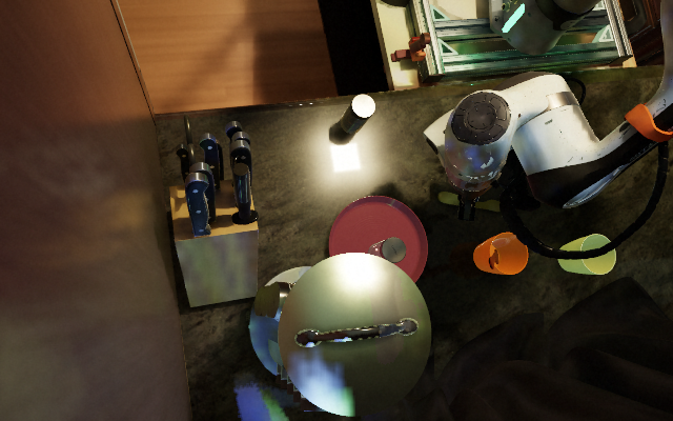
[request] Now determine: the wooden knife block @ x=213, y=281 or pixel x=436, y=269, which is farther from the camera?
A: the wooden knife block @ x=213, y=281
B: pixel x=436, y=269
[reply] B
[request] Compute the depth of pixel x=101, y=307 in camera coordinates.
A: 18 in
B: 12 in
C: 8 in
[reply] B
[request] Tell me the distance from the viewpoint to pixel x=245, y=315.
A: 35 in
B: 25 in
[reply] A
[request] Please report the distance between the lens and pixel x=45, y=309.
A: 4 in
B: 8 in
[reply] B
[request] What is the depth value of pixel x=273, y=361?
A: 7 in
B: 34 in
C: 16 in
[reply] B
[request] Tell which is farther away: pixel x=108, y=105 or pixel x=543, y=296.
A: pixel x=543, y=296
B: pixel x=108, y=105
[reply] A
